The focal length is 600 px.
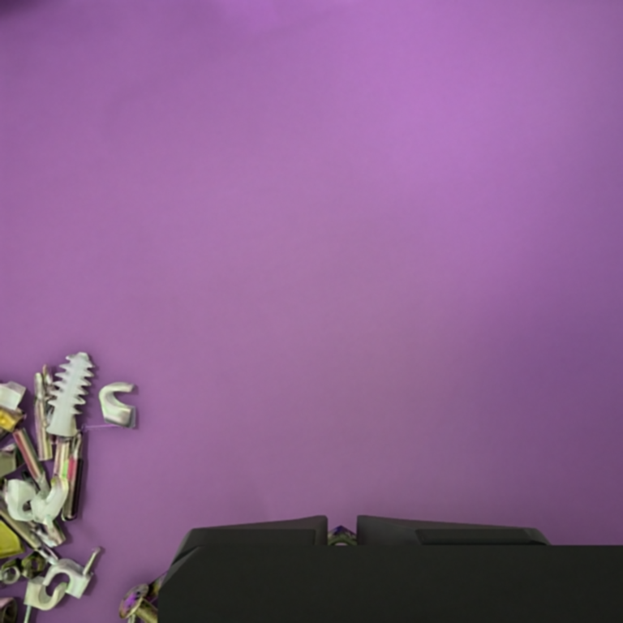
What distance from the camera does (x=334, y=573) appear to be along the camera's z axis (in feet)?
0.248

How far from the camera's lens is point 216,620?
69 mm

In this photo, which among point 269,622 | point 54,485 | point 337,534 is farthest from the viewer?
point 54,485

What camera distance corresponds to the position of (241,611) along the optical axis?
0.229 ft

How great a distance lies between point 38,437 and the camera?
20.3 centimetres

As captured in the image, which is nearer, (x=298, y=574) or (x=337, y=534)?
(x=298, y=574)

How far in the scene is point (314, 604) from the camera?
71mm

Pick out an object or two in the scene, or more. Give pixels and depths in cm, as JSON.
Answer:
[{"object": "white cable clip", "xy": [79, 579], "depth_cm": 20.5}]

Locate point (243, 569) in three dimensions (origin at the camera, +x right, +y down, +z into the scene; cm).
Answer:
(-0.9, 3.3, 7.6)

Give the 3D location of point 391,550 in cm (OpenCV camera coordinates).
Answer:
(1.1, 3.2, 7.9)

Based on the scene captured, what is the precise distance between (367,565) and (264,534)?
0.015 meters

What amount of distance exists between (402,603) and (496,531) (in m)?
0.020

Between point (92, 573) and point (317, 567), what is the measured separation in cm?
16.5

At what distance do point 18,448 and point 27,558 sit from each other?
0.038m

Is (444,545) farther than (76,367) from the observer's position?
No

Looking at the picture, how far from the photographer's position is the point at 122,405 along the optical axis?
0.204 metres

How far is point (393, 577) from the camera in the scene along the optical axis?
0.075 m

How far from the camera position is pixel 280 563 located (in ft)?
0.253
